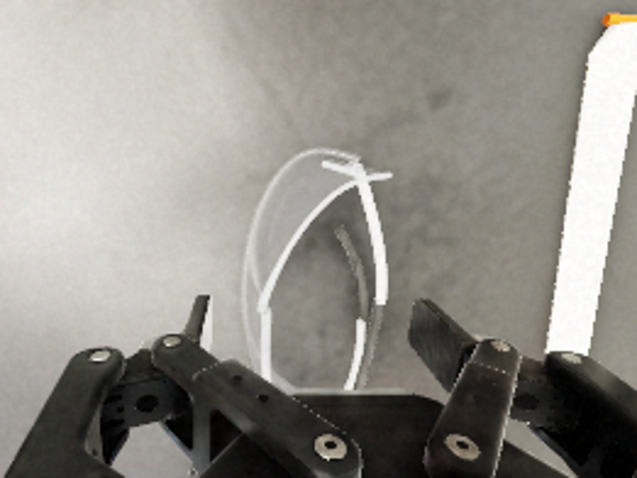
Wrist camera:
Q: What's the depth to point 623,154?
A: 21.3 cm
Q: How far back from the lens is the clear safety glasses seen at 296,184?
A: 16.0 cm
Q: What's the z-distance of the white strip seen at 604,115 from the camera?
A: 20.4 cm
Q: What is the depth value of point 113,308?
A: 18.8 cm
